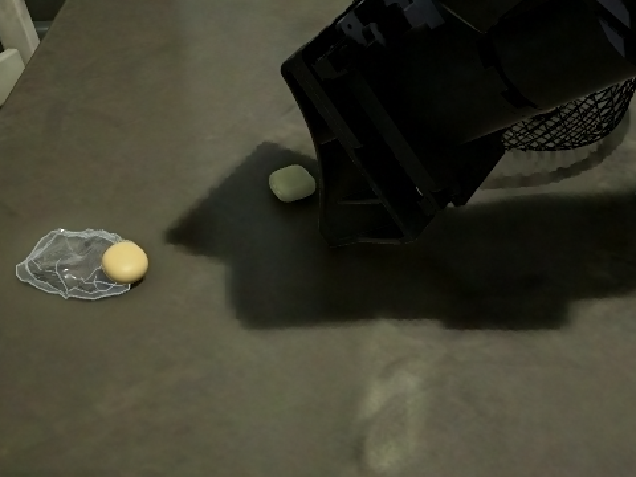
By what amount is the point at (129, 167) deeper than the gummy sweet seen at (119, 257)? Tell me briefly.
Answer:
About 0.079 m.
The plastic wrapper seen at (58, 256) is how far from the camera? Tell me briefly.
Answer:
The camera is 0.529 m from the plastic wrapper seen at (58, 256).
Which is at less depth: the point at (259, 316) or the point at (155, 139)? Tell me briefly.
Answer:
That would be the point at (259, 316).
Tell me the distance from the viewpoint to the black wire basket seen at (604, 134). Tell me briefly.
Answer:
Roughly 0.592 m from the viewpoint.
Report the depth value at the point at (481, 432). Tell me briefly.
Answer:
Depth: 0.459 m.
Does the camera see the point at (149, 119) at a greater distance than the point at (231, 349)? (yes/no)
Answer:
Yes
